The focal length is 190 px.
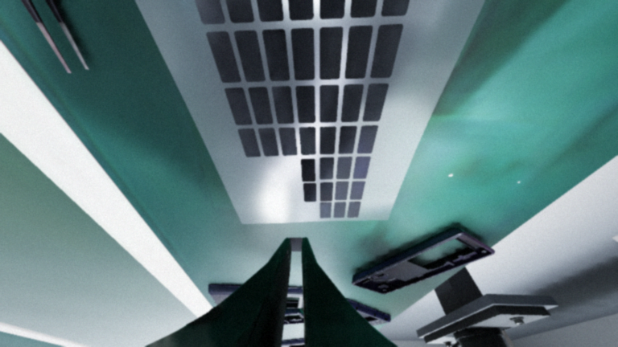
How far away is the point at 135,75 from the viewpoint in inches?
3.33

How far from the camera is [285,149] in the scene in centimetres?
10.7

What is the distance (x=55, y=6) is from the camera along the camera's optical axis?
67 mm

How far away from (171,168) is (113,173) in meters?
0.04

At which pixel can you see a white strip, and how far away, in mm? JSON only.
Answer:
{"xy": [19, 126], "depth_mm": 100}

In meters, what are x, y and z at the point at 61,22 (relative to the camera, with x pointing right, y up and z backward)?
(-0.091, 0.055, -0.070)

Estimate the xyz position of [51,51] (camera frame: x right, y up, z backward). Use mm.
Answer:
(-105, 50, -79)

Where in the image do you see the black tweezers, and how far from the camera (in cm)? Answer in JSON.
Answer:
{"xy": [26, 3], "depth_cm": 6.1}

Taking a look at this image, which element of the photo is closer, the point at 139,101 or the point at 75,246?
the point at 139,101

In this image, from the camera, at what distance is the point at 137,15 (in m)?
0.07

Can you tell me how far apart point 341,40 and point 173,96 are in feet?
0.26

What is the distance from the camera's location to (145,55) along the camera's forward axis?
0.08 metres

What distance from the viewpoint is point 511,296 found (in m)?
0.27

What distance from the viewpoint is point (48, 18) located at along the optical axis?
72 mm

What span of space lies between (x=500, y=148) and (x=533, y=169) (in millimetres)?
36

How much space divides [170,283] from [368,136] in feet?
0.95

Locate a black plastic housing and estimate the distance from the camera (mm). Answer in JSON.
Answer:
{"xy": [387, 282], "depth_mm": 230}

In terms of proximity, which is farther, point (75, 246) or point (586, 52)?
point (75, 246)

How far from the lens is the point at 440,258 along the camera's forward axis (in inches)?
7.71

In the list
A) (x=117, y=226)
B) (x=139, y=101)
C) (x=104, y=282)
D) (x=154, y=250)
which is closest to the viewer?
(x=139, y=101)
